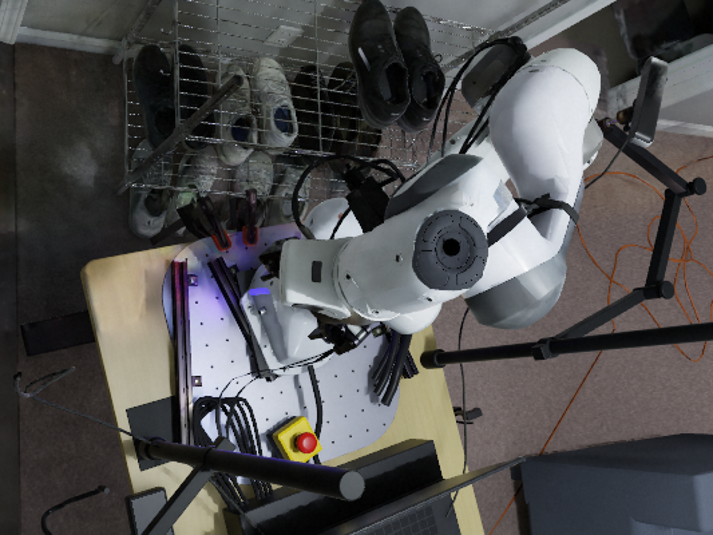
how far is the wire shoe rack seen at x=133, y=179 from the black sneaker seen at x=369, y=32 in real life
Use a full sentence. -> The vector from the black sneaker seen at x=369, y=32 to the wire shoe rack seen at x=133, y=179 has a length of 69 cm.
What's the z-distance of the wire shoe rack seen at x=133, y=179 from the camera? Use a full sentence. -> The image puts the wire shoe rack seen at x=133, y=179 at a depth of 197 cm.
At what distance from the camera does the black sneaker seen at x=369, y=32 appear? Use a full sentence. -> Measured from the camera, the black sneaker seen at x=369, y=32 is 183 cm away.
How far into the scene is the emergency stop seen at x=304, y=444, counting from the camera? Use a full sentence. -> Measured from the camera, the emergency stop seen at x=304, y=444 is 139 cm away.
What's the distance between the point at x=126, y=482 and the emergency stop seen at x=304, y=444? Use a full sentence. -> The distance from the point at x=126, y=482 to the emergency stop seen at x=304, y=444 is 85 cm.
